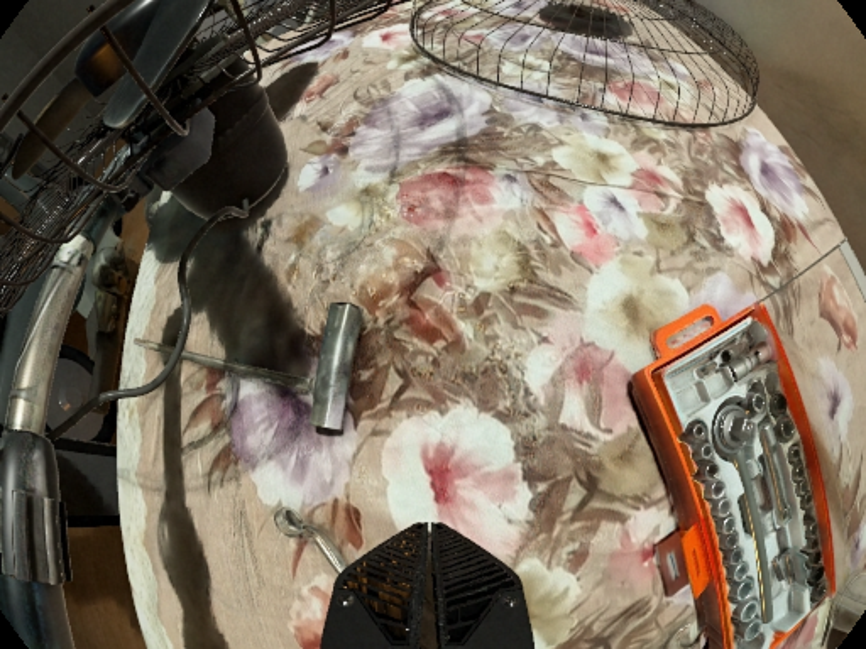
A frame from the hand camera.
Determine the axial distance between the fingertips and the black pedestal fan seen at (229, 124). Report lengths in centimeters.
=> 10.5
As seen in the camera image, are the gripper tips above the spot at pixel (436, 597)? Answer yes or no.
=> yes
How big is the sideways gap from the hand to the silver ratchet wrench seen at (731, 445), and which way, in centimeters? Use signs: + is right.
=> +17.3
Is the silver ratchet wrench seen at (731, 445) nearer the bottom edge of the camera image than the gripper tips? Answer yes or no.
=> no
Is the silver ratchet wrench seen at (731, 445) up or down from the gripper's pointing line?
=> up
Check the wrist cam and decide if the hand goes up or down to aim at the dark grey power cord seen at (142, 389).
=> up
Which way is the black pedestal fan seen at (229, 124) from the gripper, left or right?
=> left
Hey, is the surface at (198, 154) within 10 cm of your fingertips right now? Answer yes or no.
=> no
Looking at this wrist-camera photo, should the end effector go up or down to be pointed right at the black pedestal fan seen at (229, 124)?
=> up
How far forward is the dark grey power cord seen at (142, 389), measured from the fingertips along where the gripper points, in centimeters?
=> 2.0
